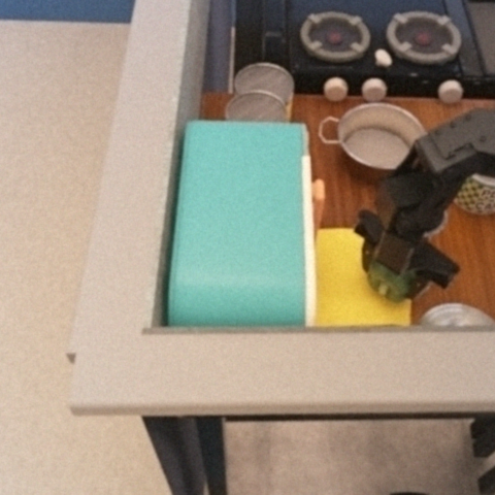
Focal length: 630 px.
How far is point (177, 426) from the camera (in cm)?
69.0
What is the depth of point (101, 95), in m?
1.761
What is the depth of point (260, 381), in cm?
41.3
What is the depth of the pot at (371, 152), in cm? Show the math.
Physical span ≈ 9.2 cm
Edges: (342, 160), (396, 106)
Span in the image = √((396 - 342)² + (160 - 106)²) = 76 px
Depth = focal length · physical span / span in the image = 630 · 9.2 / 76 = 76.3 cm
